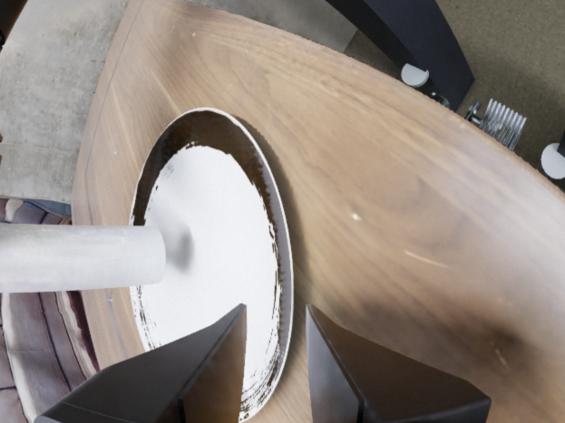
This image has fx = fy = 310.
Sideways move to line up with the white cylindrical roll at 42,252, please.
I need to move sideways to line up with the white cylindrical roll, and the move is 14 cm left.
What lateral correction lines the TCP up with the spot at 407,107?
Taken left-right from the claw, the spot at 407,107 is located 6 cm right.
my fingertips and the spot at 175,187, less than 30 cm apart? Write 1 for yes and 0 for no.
1
